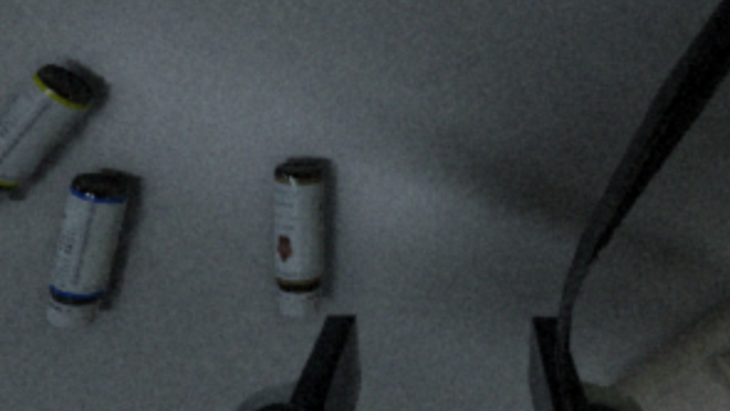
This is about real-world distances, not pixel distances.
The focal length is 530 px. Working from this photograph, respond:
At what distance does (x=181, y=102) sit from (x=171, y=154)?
0.028 m

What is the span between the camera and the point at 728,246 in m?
0.270

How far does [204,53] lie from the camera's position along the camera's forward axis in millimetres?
279

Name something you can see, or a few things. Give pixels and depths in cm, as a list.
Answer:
- white vial (305,216): 27.1 cm

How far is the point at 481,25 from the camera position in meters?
0.258

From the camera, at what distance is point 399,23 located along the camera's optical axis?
0.861 feet

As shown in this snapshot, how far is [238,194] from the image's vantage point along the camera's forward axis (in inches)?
11.65

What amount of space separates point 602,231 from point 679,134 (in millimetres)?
13

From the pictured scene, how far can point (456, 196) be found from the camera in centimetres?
28.2

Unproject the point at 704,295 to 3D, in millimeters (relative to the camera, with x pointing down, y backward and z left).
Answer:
(53, -279, -202)

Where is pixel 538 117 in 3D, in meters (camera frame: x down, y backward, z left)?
(-0.047, -0.265, -0.094)

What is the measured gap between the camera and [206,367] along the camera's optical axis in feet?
1.069

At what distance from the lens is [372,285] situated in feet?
0.987
